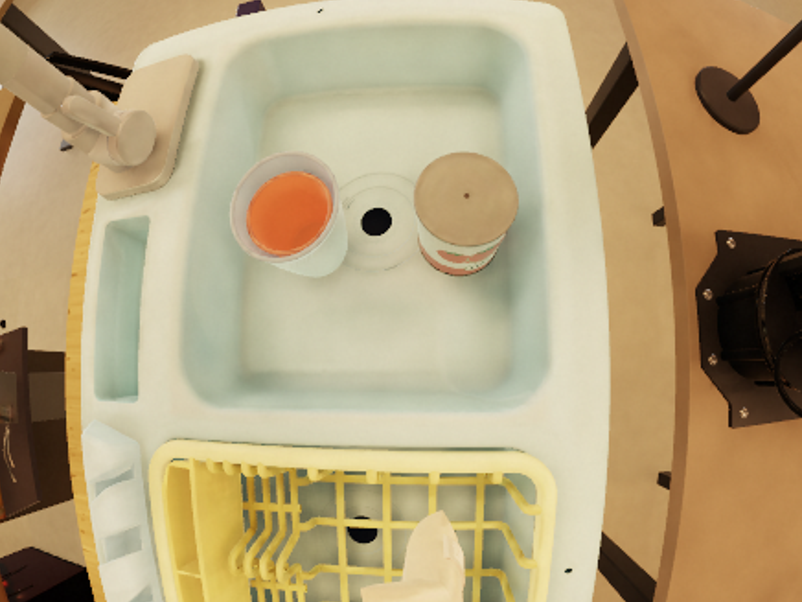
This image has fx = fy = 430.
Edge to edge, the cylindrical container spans 4.3 centimetres.
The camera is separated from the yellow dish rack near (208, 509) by 17.3 centimetres.
